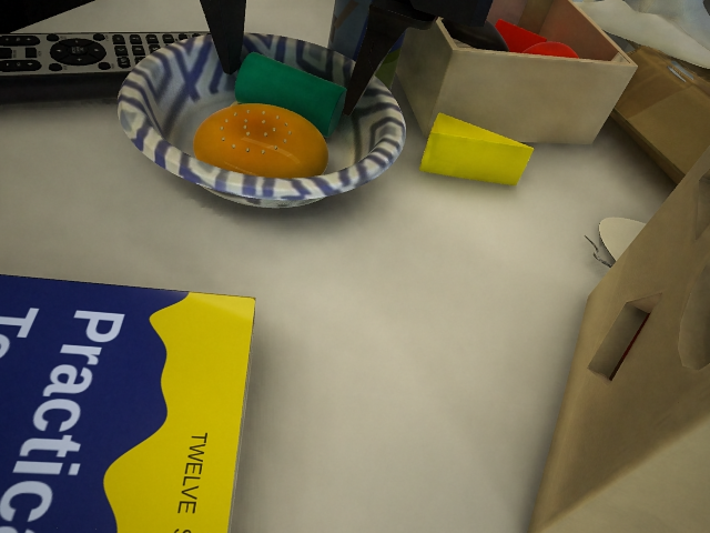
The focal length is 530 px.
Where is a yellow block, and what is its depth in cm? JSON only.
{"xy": [482, 148], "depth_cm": 31.6}
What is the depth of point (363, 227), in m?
0.287
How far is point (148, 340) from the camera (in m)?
0.173
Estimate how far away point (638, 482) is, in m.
0.144
